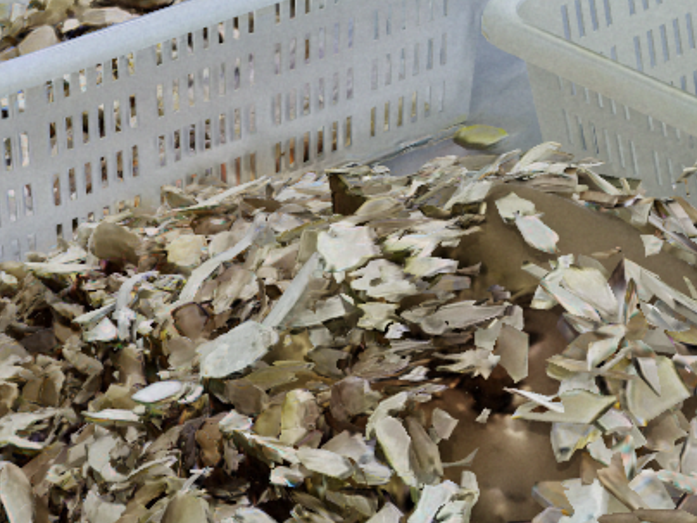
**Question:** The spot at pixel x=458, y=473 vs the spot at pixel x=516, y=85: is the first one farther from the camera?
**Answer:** Nope.

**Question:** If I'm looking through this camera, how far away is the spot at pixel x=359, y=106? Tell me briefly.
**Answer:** 6.1 feet, roughly.

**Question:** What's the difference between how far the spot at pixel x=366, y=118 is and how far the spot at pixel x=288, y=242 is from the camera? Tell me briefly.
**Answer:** Around 1.5 feet, I think.

